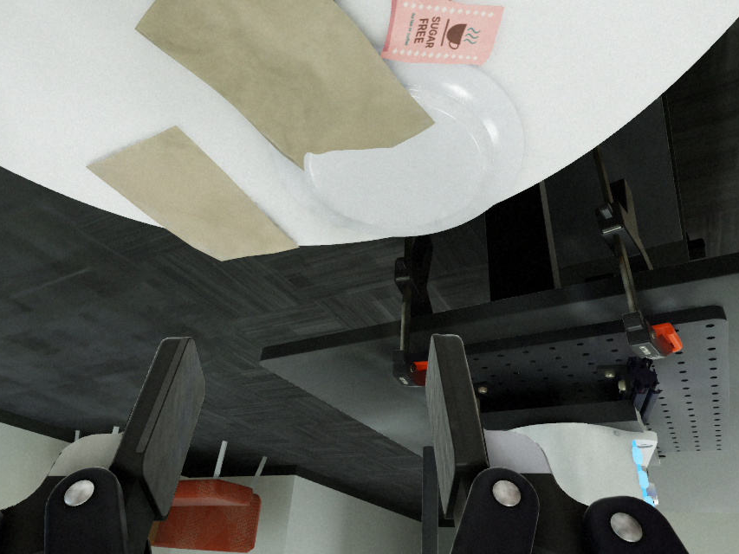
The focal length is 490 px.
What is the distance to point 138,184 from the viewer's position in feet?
1.346

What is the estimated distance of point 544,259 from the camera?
0.574 m

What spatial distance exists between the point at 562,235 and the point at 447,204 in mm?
950

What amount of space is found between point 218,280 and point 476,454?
6.362 ft

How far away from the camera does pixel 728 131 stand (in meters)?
1.188

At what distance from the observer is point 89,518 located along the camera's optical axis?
8.1cm

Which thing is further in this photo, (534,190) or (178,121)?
(534,190)

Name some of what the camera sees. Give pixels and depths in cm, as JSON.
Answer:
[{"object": "clear plastic disc", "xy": [481, 165], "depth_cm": 35.4}, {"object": "brown napkin", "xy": [352, 90], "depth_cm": 30.7}, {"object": "pink sweetener packet", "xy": [455, 38], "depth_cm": 28.3}]

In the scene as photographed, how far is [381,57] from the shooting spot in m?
0.294

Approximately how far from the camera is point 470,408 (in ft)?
0.342

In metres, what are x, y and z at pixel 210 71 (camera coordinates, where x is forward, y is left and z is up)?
(0.314, 0.102, 0.133)

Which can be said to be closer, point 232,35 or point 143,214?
point 232,35

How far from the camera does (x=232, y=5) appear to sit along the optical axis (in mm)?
275

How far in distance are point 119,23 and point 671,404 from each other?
657mm

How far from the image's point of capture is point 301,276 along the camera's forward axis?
1.863 metres

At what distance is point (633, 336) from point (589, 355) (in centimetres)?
12.2

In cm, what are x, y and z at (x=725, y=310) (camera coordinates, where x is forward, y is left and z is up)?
(42.0, -29.9, -2.8)
